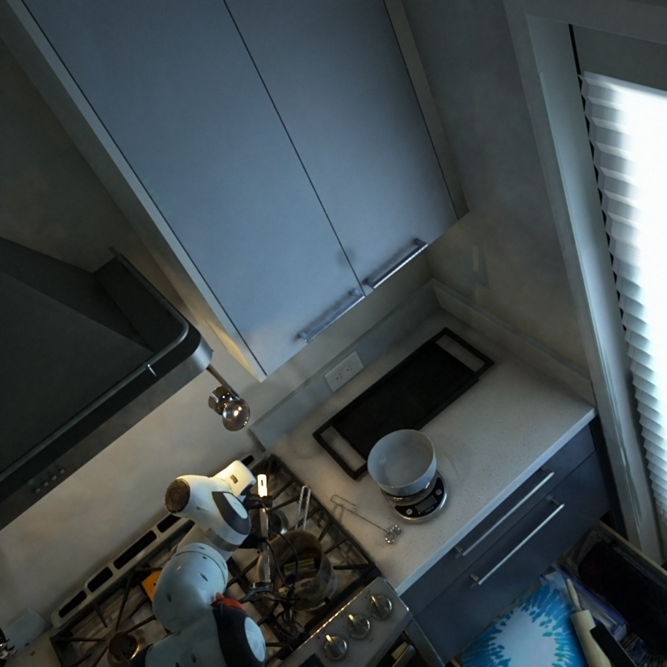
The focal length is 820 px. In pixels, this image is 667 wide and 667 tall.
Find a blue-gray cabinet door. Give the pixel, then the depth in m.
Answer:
(270, 279), 1.785 m

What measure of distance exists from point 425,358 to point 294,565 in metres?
0.738

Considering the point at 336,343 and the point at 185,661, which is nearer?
the point at 185,661

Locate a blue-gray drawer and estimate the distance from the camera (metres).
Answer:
(557, 527), 2.347 metres

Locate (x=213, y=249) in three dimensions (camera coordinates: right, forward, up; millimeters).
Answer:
(-243, 1672, 172)

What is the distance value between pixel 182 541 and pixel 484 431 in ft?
2.997

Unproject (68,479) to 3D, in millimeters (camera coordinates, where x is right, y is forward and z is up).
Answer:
(-684, 2118, -375)

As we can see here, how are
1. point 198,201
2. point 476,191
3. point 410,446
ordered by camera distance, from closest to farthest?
point 198,201 → point 476,191 → point 410,446

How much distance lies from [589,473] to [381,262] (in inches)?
35.75

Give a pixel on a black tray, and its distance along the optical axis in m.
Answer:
(417,398), 2.342 m

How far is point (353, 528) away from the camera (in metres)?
2.145

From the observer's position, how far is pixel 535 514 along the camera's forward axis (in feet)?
7.369

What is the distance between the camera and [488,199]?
6.288 ft

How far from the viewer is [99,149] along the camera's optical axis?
1.518 meters

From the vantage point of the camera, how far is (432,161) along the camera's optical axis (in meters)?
1.901

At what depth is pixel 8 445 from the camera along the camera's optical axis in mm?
1539

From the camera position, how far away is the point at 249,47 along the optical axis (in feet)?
5.012

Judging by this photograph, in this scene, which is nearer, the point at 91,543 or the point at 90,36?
the point at 90,36

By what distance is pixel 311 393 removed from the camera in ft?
7.995

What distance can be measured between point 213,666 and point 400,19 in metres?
1.271
